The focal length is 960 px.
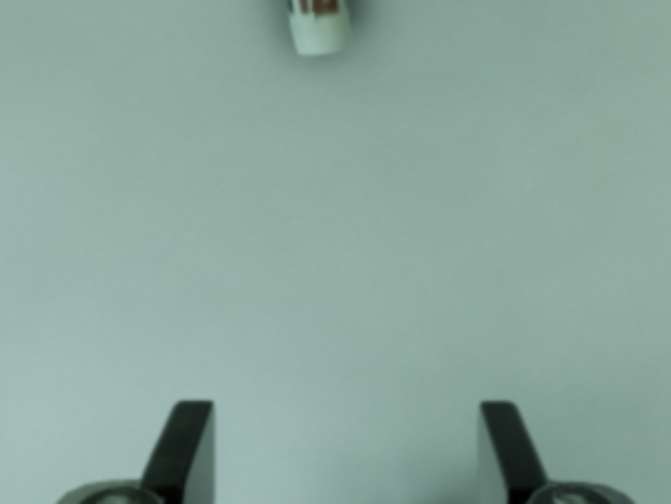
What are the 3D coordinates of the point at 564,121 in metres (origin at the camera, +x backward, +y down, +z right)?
(-0.311, -0.043, 0.075)

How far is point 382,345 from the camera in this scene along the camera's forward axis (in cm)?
34.9

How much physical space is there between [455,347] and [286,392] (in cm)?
6.4

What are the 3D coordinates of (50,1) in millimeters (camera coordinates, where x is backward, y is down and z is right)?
(-297, -79, -90)

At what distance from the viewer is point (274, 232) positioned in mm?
330

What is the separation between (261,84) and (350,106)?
0.097 feet

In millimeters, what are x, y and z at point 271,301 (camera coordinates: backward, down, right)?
(-342, 16, -22)

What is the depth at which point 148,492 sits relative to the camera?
0.438 ft

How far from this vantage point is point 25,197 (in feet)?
1.071

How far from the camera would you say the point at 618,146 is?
31.4 centimetres

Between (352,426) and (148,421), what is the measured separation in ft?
0.246

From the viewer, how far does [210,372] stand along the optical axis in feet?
1.164

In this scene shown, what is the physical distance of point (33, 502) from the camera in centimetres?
38.1

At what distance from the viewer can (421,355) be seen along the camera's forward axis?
0.350m

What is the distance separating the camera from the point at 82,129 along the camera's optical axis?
31.5 centimetres

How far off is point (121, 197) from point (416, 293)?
0.350 ft
